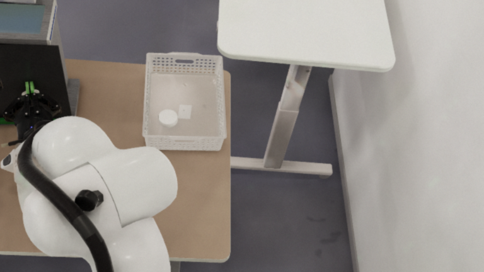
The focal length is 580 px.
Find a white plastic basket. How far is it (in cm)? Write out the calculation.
Position in the image: (195, 120)
Opposite edges: (143, 101), (224, 101)
Apparent size = 224 - 143 = 81 px
Real size ≈ 21.3 cm
Distance from the camera = focal length · real size / apparent size = 580 · 21.3 / 81 = 152.5 cm
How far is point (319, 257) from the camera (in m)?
2.367
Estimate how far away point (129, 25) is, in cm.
301.3
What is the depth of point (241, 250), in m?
2.344
